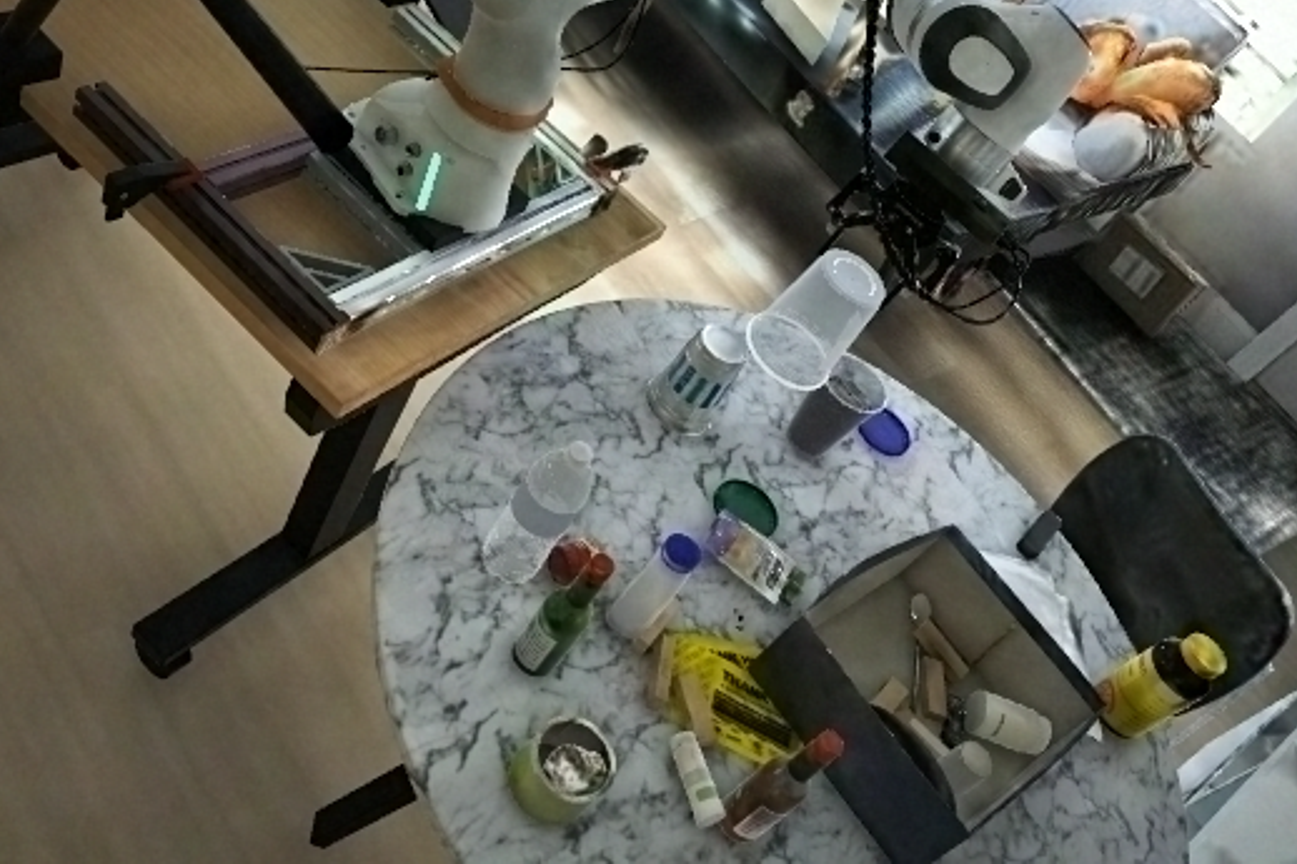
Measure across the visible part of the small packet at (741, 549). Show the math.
Actual span ≈ 11.4 cm
Opposite edges: (711, 526), (787, 583)
Apparent span = √((787 − 711)² + (583 − 526)²) = 95 px
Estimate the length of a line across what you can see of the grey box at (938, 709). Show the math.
Actual span ≈ 29.8 cm
Opposite edges: (833, 583), (1013, 799)
Apparent span = √((1013 − 833)² + (799 − 583)²) = 281 px
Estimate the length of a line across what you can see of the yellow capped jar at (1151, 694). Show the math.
Actual span ≈ 7.8 cm
Opposite edges: (1131, 661), (1166, 718)
Apparent span = √((1166 − 1131)² + (718 − 661)²) = 67 px
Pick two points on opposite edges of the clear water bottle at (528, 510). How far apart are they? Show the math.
Actual span ≈ 6.2 cm
Opposite edges: (510, 498), (562, 533)
Apparent span = √((562 − 510)² + (533 − 498)²) = 63 px
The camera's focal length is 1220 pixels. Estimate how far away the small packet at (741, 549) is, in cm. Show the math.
Distance = focal length × actual span / apparent span = 1220 × 11.4 / 95 = 146.4 cm
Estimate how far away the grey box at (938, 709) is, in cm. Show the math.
Distance = focal length × actual span / apparent span = 1220 × 29.8 / 281 = 129.4 cm
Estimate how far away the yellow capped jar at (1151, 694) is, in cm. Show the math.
Distance = focal length × actual span / apparent span = 1220 × 7.8 / 67 = 142.0 cm
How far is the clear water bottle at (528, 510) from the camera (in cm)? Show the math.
Distance = focal length × actual span / apparent span = 1220 × 6.2 / 63 = 120.1 cm
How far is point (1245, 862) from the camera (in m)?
1.70
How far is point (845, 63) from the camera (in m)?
3.01
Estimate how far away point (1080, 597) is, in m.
1.68
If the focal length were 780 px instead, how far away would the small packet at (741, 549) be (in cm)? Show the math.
Distance = focal length × actual span / apparent span = 780 × 11.4 / 95 = 93.6 cm
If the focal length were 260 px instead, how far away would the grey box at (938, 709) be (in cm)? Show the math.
Distance = focal length × actual span / apparent span = 260 × 29.8 / 281 = 27.6 cm
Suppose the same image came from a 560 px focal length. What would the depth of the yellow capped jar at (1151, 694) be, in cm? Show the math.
Distance = focal length × actual span / apparent span = 560 × 7.8 / 67 = 65.2 cm
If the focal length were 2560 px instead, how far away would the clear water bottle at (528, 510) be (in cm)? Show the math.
Distance = focal length × actual span / apparent span = 2560 × 6.2 / 63 = 251.9 cm
